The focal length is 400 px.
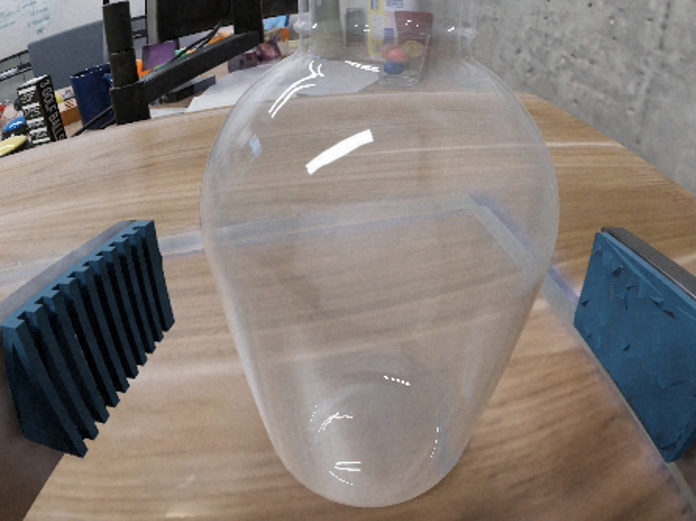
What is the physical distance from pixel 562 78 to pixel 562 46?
0.043 metres

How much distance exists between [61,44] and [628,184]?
190.2 centimetres

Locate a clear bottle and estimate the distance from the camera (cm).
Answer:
(355,231), 4.1 cm

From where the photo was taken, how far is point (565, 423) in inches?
4.88

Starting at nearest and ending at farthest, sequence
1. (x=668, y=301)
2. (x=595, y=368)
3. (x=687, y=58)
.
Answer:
1. (x=668, y=301)
2. (x=595, y=368)
3. (x=687, y=58)

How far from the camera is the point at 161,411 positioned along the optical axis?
0.132 m

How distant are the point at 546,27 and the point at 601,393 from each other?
478mm

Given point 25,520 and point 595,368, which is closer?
point 25,520

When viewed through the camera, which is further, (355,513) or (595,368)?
(595,368)

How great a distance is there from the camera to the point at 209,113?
39.1 cm

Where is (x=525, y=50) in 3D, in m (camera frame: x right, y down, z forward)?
(0.248, -0.295, 0.468)

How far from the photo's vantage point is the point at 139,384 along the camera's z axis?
0.459 ft

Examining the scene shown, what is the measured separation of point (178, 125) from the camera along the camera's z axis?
366 millimetres

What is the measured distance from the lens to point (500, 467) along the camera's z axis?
0.375ft

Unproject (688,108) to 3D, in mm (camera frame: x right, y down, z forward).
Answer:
(308, -136, 248)

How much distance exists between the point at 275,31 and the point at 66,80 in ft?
3.927

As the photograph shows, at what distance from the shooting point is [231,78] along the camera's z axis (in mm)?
714

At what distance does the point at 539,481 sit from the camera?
10.8 cm
